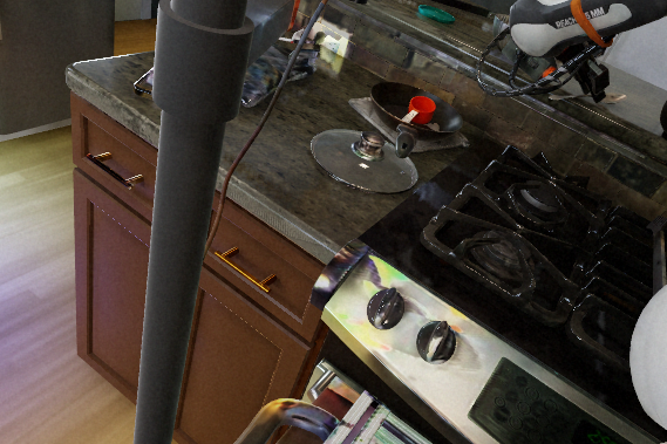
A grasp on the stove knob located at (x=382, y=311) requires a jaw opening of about 1.8 inches.
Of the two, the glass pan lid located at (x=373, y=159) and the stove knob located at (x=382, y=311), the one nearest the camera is the stove knob.
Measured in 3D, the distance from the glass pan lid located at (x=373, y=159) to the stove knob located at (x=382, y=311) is 12.2 inches.
